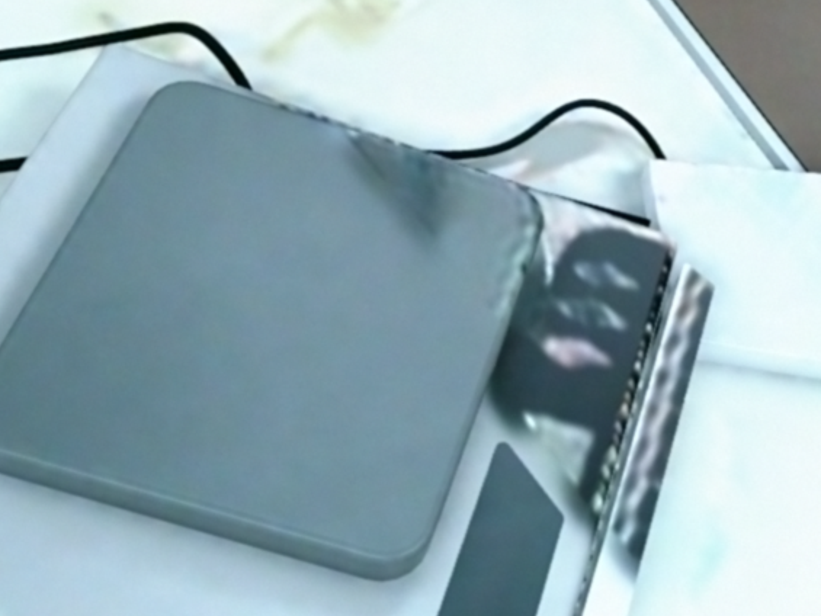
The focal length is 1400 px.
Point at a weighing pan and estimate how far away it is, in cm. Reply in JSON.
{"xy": [326, 317], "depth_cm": 35.3}
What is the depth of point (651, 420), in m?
0.36
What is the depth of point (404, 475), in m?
0.33
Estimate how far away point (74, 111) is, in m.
0.40
